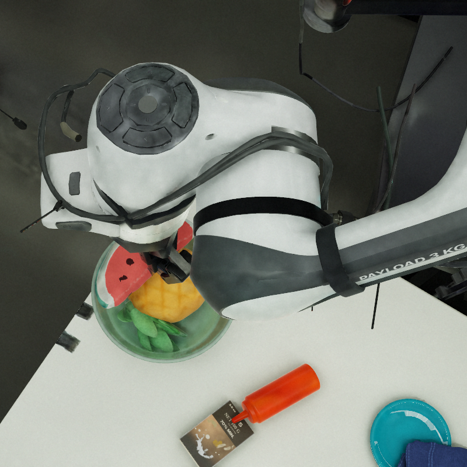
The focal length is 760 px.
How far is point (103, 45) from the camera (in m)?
1.93
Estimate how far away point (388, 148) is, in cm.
109.0
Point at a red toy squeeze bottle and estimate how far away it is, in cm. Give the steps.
Location: (285, 390)
Endpoints: (232, 421), (315, 374)
Size in the image = sqrt((315 - 232)^2 + (421 - 374)^2) = 95 px
Actual size: about 11.4 cm
Depth = focal length * actual size / size in the image = 760 * 11.4 / 95 = 91.2 cm
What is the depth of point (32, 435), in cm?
87.5
